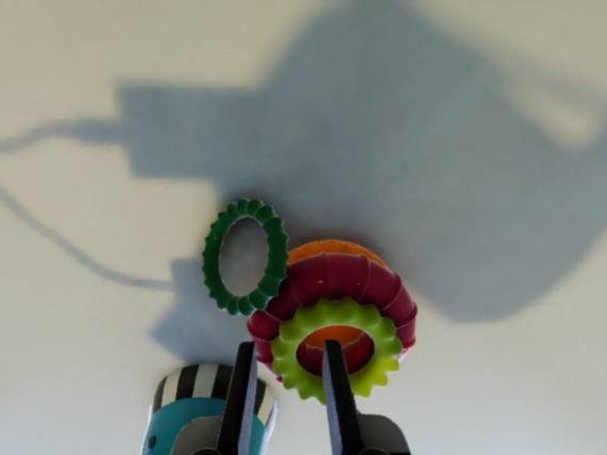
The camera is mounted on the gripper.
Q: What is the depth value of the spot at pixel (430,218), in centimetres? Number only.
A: 16.3
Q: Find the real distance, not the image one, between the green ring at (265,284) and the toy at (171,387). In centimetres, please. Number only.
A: 14.3
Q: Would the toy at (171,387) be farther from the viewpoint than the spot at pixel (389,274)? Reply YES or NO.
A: YES
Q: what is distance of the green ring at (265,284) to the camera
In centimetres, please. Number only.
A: 11.8
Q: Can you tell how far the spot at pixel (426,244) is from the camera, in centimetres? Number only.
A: 17.0
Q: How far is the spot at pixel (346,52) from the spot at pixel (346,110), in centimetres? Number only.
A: 2.6
